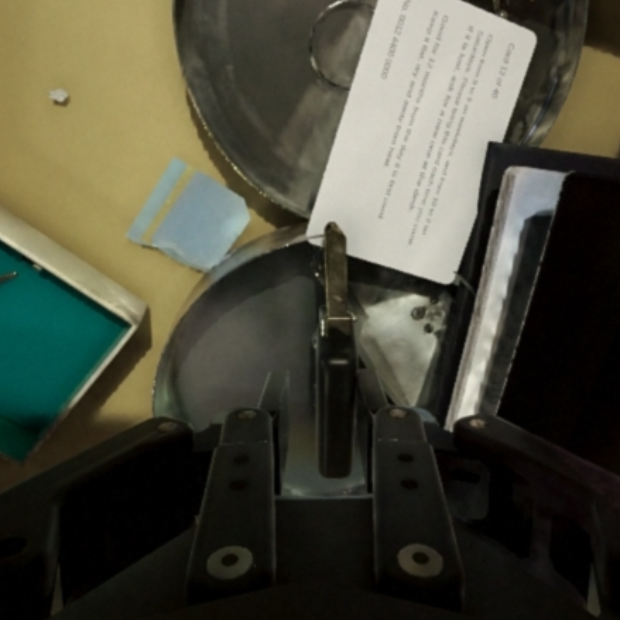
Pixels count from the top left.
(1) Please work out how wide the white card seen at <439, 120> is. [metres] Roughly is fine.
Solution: About 0.05 metres
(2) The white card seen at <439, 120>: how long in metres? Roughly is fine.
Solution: About 0.09 metres
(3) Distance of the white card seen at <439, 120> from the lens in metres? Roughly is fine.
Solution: About 0.16 metres
